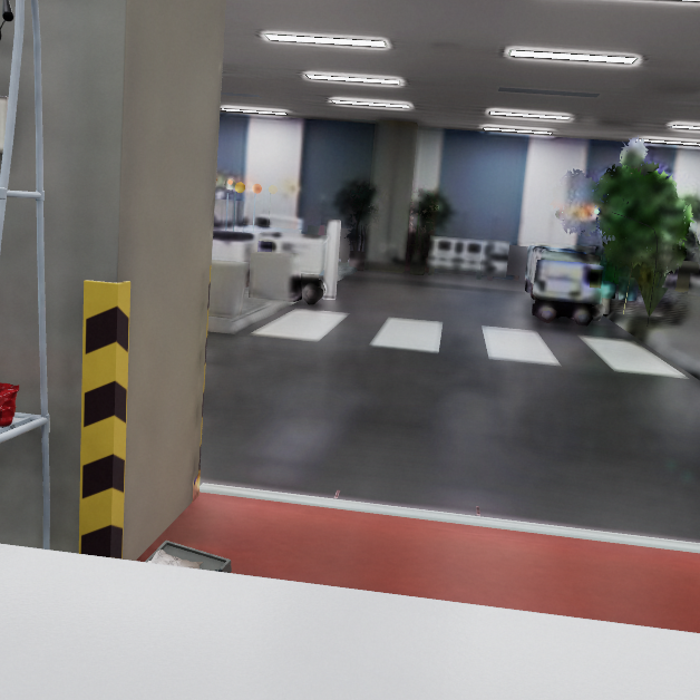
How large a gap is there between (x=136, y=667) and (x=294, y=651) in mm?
79

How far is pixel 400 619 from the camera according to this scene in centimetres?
48.5

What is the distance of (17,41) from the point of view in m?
1.76

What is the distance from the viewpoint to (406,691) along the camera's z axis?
414 mm

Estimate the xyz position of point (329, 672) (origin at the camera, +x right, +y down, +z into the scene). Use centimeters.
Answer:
(-1.0, 16.0, 42.5)

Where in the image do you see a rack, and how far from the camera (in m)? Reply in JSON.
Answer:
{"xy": [15, 69], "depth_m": 1.761}

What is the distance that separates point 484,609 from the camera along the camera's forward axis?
50.6cm

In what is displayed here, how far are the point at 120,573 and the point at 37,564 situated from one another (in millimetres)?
51

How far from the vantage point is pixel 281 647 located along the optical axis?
0.44 meters

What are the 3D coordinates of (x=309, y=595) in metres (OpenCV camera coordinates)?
(-0.024, 0.144, 0.504)

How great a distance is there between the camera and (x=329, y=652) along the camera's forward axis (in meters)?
0.44

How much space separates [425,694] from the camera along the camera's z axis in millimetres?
412

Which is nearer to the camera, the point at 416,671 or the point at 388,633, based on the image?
the point at 416,671

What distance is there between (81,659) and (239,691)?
81mm

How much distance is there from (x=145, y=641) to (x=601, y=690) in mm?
232

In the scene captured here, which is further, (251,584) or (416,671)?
(251,584)

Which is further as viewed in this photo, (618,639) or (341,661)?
(618,639)

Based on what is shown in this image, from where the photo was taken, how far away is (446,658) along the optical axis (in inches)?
17.62
